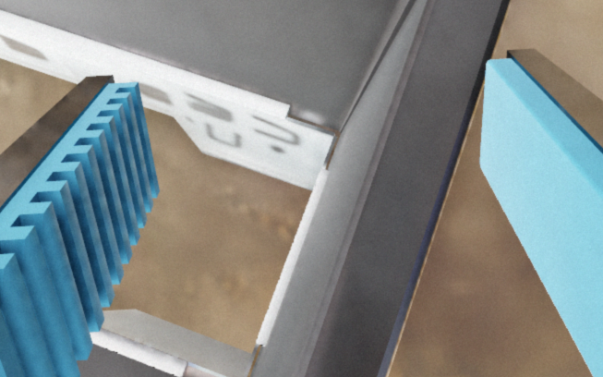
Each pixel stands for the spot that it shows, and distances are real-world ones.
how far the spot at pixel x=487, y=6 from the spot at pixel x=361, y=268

Approximately 0.051 m.

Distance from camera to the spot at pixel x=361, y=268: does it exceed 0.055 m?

yes

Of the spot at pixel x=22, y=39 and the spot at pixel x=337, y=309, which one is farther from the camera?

The spot at pixel x=22, y=39 is the more distant one.

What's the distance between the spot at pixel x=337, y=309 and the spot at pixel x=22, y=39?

About 0.099 m.

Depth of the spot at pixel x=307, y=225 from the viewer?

I'd estimate 0.129 m.

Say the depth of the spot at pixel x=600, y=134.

Maybe 0.059 m.

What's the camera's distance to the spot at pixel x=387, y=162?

0.111 m from the camera.

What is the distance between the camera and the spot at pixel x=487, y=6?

Depth: 0.114 m.

